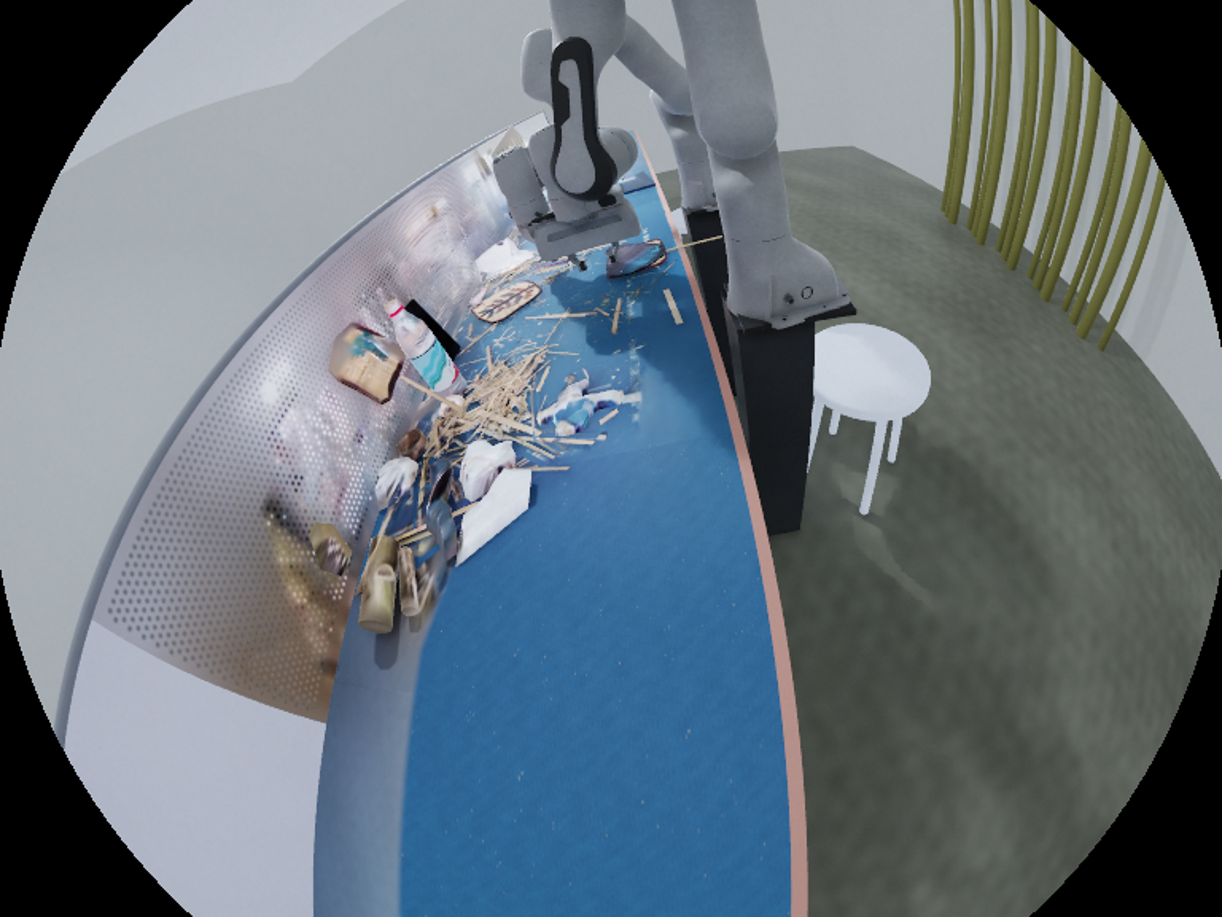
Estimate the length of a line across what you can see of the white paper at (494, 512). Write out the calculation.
Actual size ≈ 15.5 cm
Opposite edges: (456, 556), (531, 471)
Size in the image = √((531 − 456)² + (556 − 471)²) = 113 px
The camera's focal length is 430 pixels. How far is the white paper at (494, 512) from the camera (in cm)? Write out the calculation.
Distance = focal length × actual size / size in the image = 430 × 15.5 / 113 = 59.0 cm
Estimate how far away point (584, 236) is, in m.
0.718
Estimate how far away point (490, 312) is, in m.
0.978
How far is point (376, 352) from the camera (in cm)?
66.2
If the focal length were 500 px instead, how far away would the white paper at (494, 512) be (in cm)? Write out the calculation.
Distance = focal length × actual size / size in the image = 500 × 15.5 / 113 = 68.6 cm
